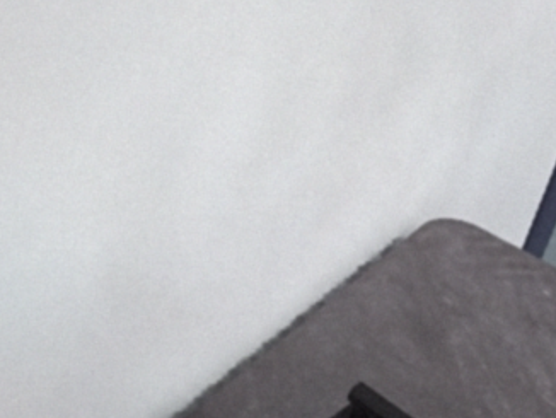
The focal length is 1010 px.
Depth-wise, the spot at (546, 176) exceeds the spot at (372, 26) by 41.2 inches.
From the lens, the spot at (82, 243) is about 31.9 inches away.
The range offset of the spot at (372, 275) beyond the spot at (69, 238) is 20.6 inches.
From the lens, the spot at (99, 31) is about 27.9 inches away.
The camera is separated from the spot at (178, 40) by 31.1 inches.
